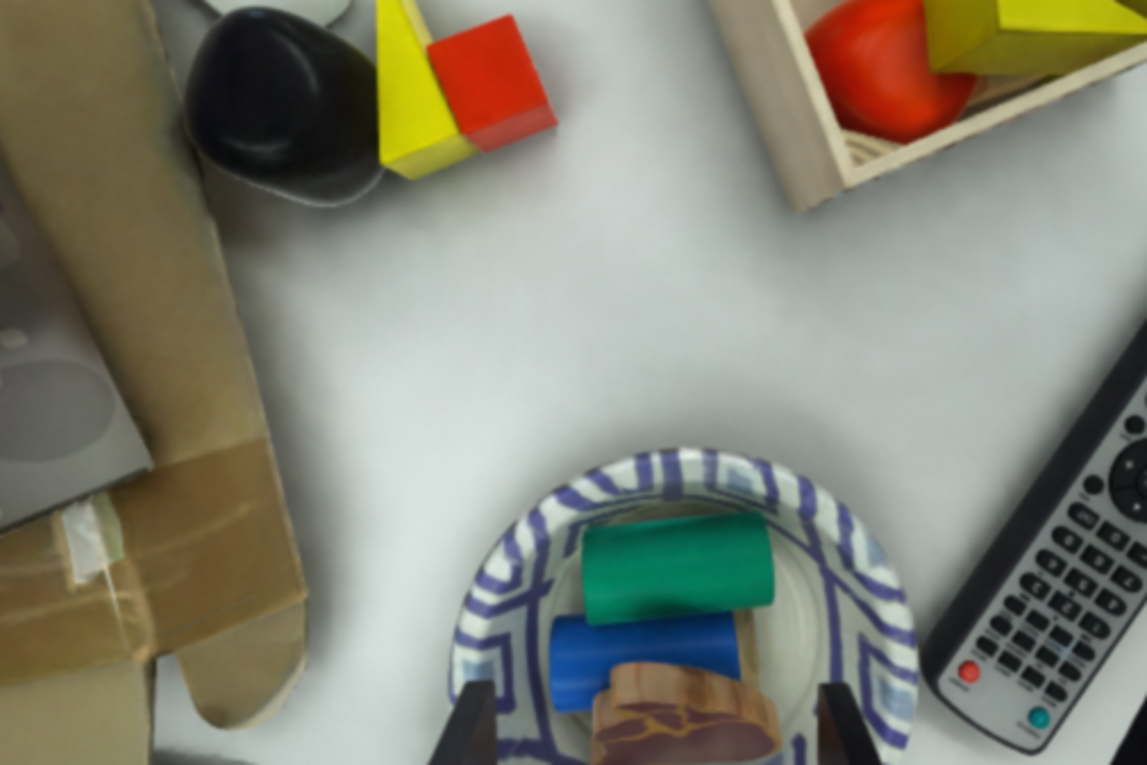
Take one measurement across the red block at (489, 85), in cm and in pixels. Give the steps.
Real size ≈ 2.9 cm
Opposite edges: (450, 102), (536, 66)
Size in the image = √((536 - 450)² + (102 - 66)²) = 93 px
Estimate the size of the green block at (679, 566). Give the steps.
Real size ≈ 6.0 cm
Opposite edges: (581, 577), (772, 557)
Size in the image = √((772 - 581)² + (577 - 557)²) = 192 px
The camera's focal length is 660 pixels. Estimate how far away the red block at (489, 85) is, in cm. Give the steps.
Depth = focal length × real size / size in the image = 660 × 2.9 / 93 = 20.6 cm
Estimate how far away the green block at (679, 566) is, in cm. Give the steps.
Depth = focal length × real size / size in the image = 660 × 6.0 / 192 = 20.6 cm
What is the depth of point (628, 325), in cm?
23.9
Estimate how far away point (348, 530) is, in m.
0.237
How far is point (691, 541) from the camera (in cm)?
20.9
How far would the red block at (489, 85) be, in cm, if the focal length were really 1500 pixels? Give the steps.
Depth = focal length × real size / size in the image = 1500 × 2.9 / 93 = 46.8 cm
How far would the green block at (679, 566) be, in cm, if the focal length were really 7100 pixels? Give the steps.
Depth = focal length × real size / size in the image = 7100 × 6.0 / 192 = 221.9 cm
